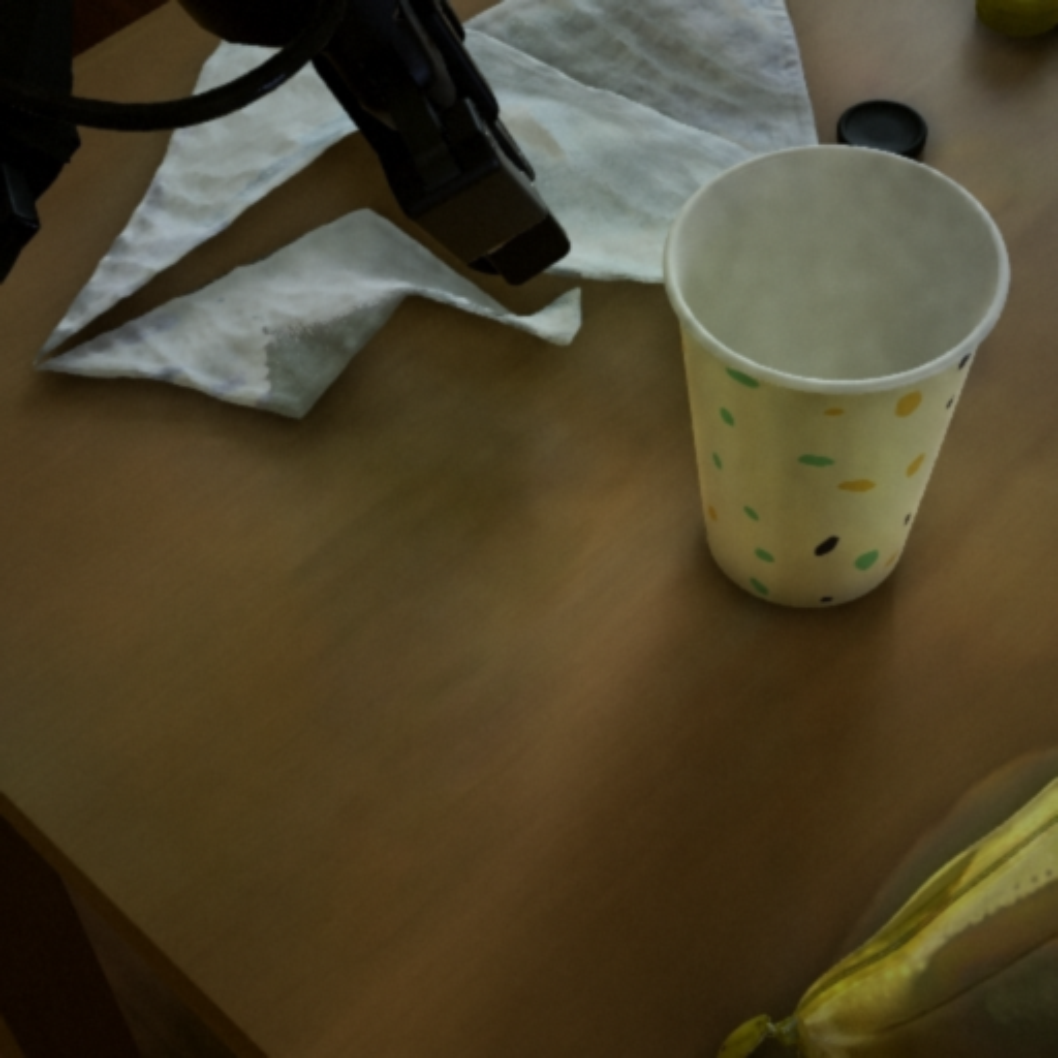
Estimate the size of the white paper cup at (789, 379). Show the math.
Actual span ≈ 12.8 cm
Edges: (715, 560), (885, 150)
Apparent span = √((885 - 715)² + (560 - 150)²) = 444 px
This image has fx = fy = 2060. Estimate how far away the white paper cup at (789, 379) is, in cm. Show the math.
Distance = focal length · actual span / apparent span = 2060 · 12.8 / 444 = 59.4 cm
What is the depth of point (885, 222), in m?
0.576
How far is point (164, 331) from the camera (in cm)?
68.3
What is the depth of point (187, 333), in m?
0.681
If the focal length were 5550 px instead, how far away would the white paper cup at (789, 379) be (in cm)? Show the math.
Distance = focal length · actual span / apparent span = 5550 · 12.8 / 444 = 160.0 cm
